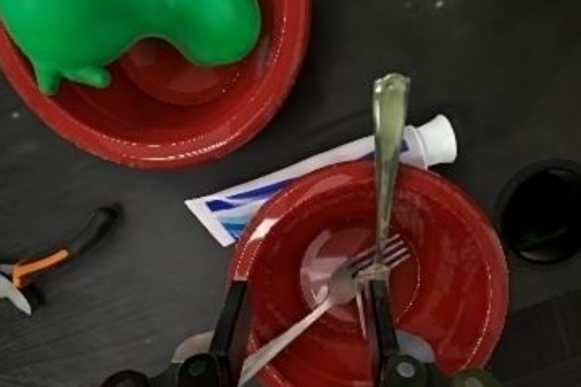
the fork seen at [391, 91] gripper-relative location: 1.5 inches to the right; 2.9 inches up; 2.2 inches forward
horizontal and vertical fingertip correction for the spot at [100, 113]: 5.0 inches to the left; 2.1 inches up
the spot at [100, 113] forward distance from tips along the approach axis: 3.8 inches
